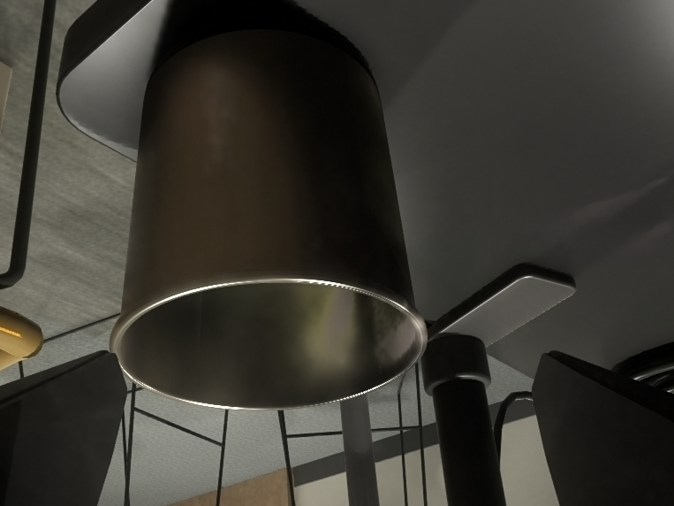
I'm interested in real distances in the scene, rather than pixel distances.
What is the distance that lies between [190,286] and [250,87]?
4.8 centimetres

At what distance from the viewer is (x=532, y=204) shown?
24.4 centimetres

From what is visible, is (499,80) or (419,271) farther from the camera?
(419,271)

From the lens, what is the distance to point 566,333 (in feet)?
1.084

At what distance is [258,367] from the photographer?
0.190 metres

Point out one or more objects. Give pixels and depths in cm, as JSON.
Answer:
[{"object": "metal cup", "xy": [297, 213], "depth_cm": 14.1}]

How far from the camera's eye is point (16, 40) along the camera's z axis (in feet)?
4.126

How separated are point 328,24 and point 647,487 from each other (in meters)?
0.124

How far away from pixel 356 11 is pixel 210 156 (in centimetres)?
5.2

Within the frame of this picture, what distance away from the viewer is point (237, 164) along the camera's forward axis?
5.79 inches

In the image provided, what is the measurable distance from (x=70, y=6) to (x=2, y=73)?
0.585 ft

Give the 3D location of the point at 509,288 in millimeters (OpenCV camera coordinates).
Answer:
(64, 13, 280)

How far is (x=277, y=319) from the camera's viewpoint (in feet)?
0.645

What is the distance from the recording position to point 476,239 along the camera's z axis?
0.260 m

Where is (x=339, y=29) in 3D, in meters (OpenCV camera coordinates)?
(0.001, -0.052, 0.177)

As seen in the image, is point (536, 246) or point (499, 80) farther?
point (536, 246)

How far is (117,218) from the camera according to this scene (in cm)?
170.9
